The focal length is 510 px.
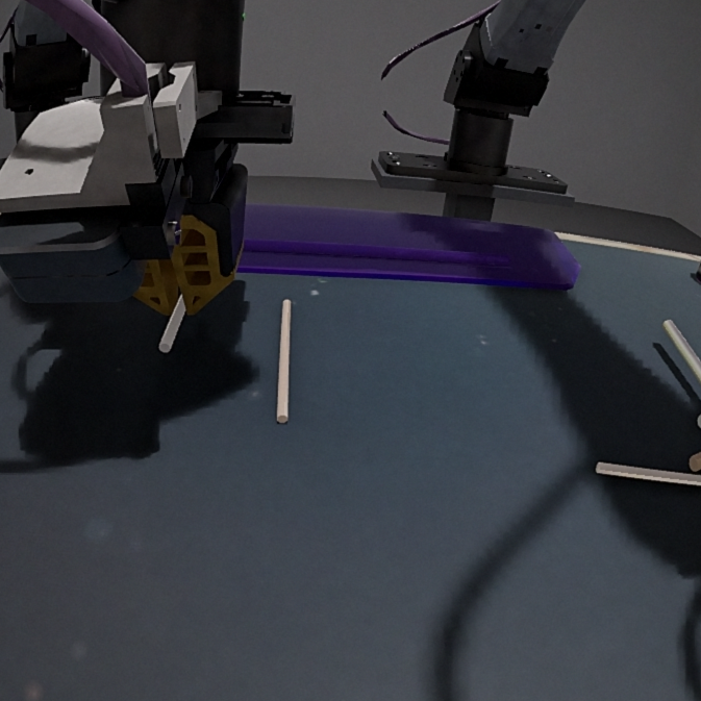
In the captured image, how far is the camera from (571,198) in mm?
486

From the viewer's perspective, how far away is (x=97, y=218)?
115 millimetres

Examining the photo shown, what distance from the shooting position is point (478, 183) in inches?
18.74

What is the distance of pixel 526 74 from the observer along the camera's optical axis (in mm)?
388

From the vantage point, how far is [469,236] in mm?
356

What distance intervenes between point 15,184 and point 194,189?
6.9 cm

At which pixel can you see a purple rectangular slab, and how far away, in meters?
(275,234), 0.332 meters

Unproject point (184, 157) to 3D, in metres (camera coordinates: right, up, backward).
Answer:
(-0.058, 0.066, -0.161)

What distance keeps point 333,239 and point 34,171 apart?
234mm

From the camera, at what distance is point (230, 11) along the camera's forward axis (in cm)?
15.1

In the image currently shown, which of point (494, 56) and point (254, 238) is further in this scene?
point (494, 56)

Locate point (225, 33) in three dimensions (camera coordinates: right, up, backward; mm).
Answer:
(-47, 112, -154)

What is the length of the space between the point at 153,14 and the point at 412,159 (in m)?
0.390

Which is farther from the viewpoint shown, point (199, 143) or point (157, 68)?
point (199, 143)

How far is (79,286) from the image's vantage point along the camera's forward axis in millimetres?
122

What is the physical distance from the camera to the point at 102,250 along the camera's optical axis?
11.2 cm

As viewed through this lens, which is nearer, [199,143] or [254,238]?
[199,143]

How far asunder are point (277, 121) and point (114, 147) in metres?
0.074
